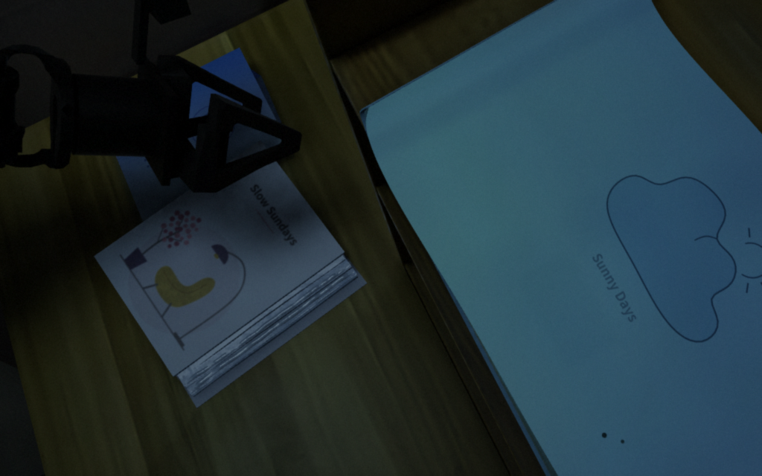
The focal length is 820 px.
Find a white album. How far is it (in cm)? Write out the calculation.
Position in the image: (234, 314)
Endpoints: (144, 333), (312, 209)
Span in the image = sqrt((312 - 144)^2 + (333 - 209)^2) = 209 px
Real span ≈ 18.3 cm
Distance from the camera = focal length * real span / span in the image = 820 * 18.3 / 209 = 71.8 cm
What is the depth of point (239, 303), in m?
0.718
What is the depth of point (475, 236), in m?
0.357
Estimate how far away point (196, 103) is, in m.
0.789
